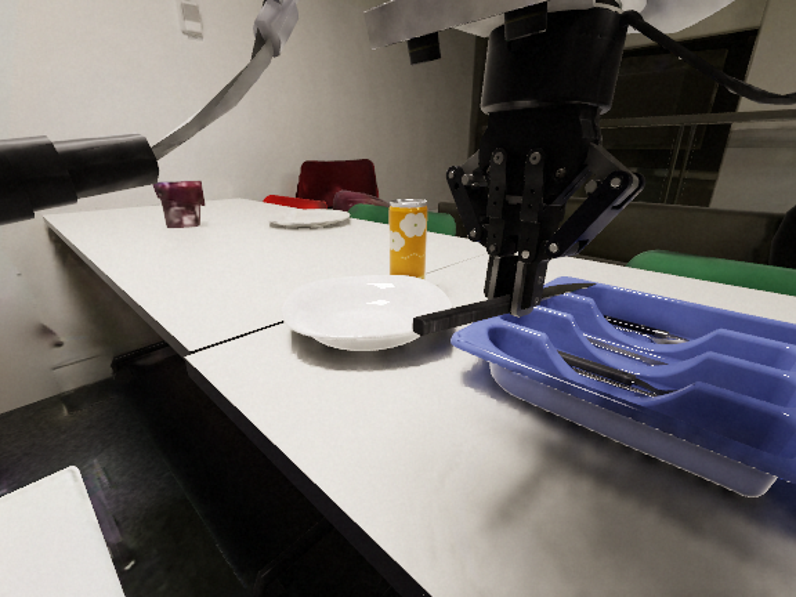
Side to side, the width of the dark red package is about 12cm.
Between the white plate @ (x=371, y=307) and the dark red package, the nearer to the camera turns out to be the white plate.
Looking at the knife @ (x=476, y=310) and the orange drink can, the camera sits closer to the knife.
The dark red package @ (x=180, y=206) and the white plate @ (x=371, y=307) sit about 89cm from each other.
